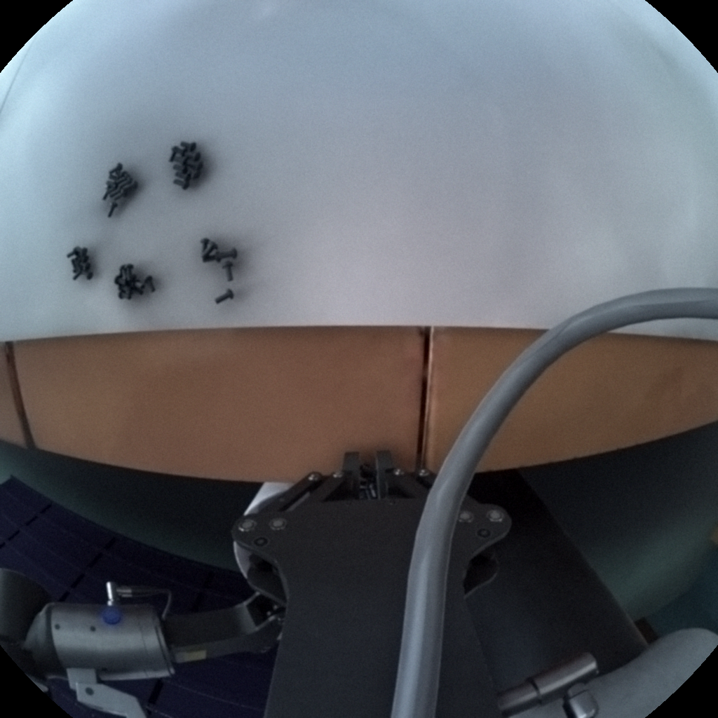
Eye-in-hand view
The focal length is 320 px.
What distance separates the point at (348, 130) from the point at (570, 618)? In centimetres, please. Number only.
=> 29.0
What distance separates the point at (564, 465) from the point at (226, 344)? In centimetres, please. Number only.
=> 131.6
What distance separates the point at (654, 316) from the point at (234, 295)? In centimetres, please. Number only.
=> 15.1
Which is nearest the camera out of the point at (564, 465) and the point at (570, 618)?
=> point at (570, 618)
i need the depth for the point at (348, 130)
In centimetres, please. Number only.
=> 12.4
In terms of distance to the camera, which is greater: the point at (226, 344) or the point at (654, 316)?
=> point at (226, 344)
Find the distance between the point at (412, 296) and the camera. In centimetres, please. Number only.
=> 14.0
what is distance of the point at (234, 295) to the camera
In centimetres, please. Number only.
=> 14.1
